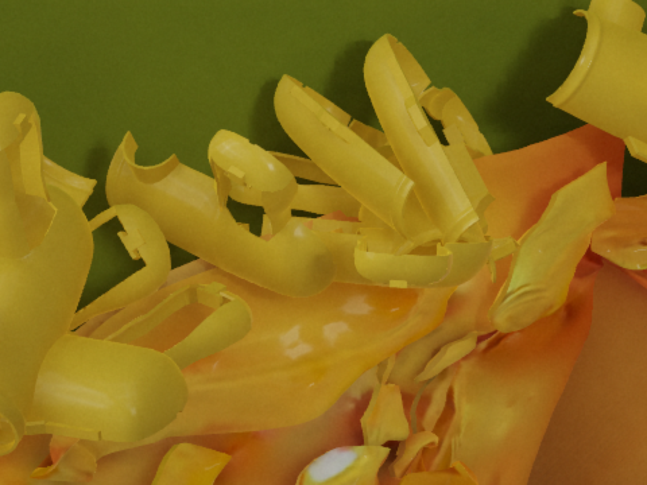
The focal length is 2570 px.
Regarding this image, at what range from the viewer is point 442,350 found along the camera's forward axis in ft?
4.613

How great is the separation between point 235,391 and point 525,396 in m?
0.197

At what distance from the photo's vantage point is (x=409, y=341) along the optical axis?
138.1 centimetres

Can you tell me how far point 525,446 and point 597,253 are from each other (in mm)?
136

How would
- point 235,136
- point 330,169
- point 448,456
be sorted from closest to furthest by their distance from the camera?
1. point 235,136
2. point 330,169
3. point 448,456

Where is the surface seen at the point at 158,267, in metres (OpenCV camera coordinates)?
(-0.080, 0.012, 1.251)

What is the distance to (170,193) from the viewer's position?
51.75 inches

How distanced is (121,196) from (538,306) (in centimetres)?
23.8

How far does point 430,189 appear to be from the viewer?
1297 mm

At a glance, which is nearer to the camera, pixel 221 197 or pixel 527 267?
pixel 221 197

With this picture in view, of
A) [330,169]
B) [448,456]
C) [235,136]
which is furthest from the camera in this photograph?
[448,456]

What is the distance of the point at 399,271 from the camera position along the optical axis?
121.6 cm

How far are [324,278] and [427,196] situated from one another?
67 millimetres

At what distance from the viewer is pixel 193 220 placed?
130.8 cm

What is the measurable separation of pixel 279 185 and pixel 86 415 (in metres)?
0.144

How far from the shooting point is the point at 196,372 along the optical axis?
52.77 inches

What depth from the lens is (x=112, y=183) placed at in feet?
4.388

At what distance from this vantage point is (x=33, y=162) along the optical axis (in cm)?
122.6

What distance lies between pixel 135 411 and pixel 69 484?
0.516ft

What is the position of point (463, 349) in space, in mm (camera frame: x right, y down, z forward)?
(77, 59, 1409)

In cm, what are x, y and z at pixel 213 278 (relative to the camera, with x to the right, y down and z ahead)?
(-5.7, 1.9, 133.2)

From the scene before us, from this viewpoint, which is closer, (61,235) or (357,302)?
(61,235)

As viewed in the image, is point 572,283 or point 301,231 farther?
point 572,283
